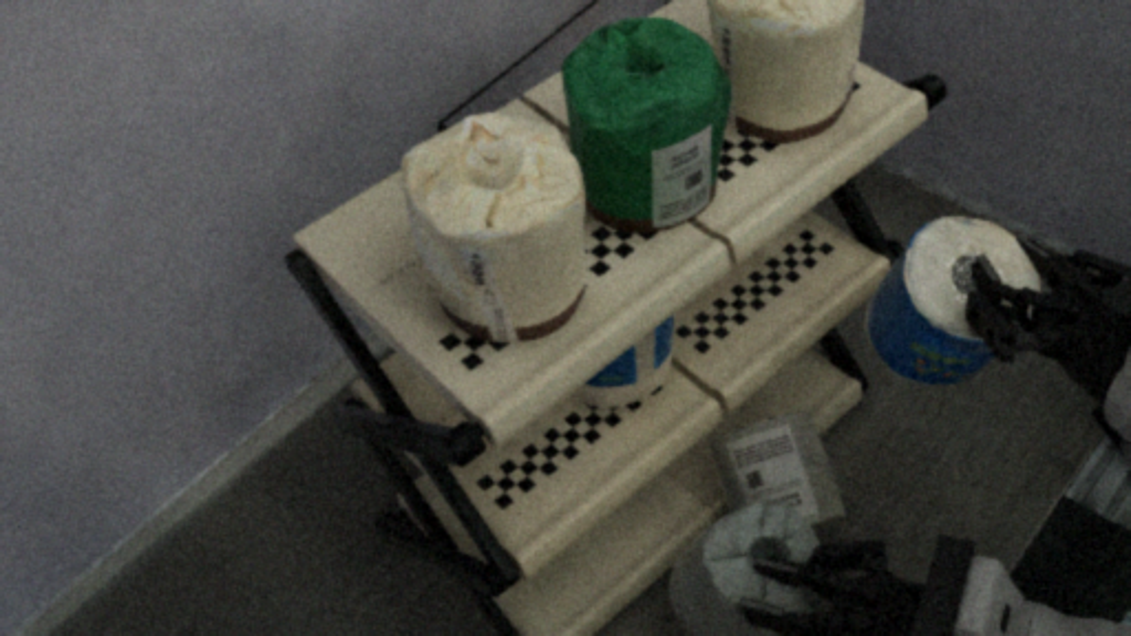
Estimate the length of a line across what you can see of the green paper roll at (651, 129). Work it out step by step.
Physical size ≈ 15.6 cm
Opposite edges: (638, 17), (664, 229)
Size in pixels = √((664 - 638)² + (229 - 17)²) = 214 px
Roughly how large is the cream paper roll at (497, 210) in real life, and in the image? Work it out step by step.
Physical size ≈ 15.9 cm
Opposite edges: (480, 114), (522, 342)
Size in pixels = √((522 - 480)² + (342 - 114)²) = 232 px
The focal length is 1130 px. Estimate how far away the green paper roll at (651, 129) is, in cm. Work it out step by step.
Depth = focal length · physical size / size in pixels = 1130 · 15.6 / 214 = 82.4 cm
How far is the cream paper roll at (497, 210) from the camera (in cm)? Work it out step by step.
Depth = focal length · physical size / size in pixels = 1130 · 15.9 / 232 = 77.4 cm
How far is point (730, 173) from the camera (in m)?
0.890
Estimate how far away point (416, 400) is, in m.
1.021
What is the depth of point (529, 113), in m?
0.947
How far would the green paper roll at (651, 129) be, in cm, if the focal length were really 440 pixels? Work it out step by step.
Depth = focal length · physical size / size in pixels = 440 · 15.6 / 214 = 32.1 cm
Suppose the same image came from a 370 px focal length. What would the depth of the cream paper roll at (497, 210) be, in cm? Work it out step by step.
Depth = focal length · physical size / size in pixels = 370 · 15.9 / 232 = 25.4 cm
